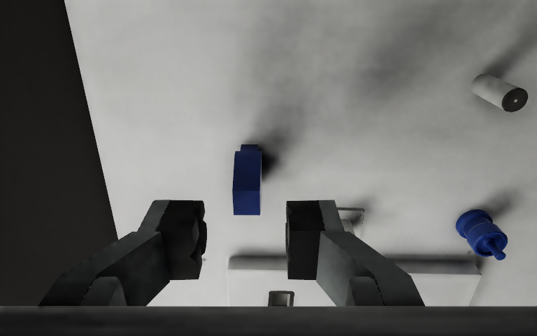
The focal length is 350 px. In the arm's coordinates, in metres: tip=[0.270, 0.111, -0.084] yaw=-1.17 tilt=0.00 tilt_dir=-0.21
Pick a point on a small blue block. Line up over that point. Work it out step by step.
Small blue block: at (247, 169)
Going straight down, the gripper lands at: (246, 204)
Gap right in the picture ≈ -0.001 m
Gap up in the picture ≈ 0.009 m
Picture right, in the arm's axes = (cos(yaw), sin(yaw)) = (cos(-1.17), sin(-1.17)) = (0.390, -0.921)
Picture up, in the arm's axes = (-sin(yaw), cos(yaw)) = (0.921, 0.390)
Move = gap right * picture right + gap up * picture up = -0.001 * (0.390, -0.921) + 0.009 * (0.921, 0.390) = (0.008, 0.004) m
Target = tip + move = (0.270, 0.111) + (0.008, 0.004) = (0.278, 0.115) m
Length of the move = sqrt(0.008^2 + 0.004^2) = 0.009 m
Lined up before moving (within 0.02 m)? 0.009 < 0.02, so yes
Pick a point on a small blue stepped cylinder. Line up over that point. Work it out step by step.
Small blue stepped cylinder: at (475, 226)
Going straight down, the gripper lands at: (246, 204)
Gap right in the picture ≈ 0.092 m
Gap up in the picture ≈ -0.023 m
Picture right, in the arm's axes = (cos(yaw), sin(yaw)) = (cos(-1.17), sin(-1.17)) = (0.390, -0.921)
Picture up, in the arm's axes = (-sin(yaw), cos(yaw)) = (0.921, 0.390)
Move = gap right * picture right + gap up * picture up = 0.092 * (0.390, -0.921) + (-0.023) * (0.921, 0.390) = (0.015, -0.094) m
Target = tip + move = (0.270, 0.111) + (0.015, -0.094) = (0.285, 0.017) m
Length of the move = sqrt(0.015^2 + (-0.094)^2) = 0.095 m
Lined up before moving (within 0.02 m)? 0.095 >= 0.02, so no
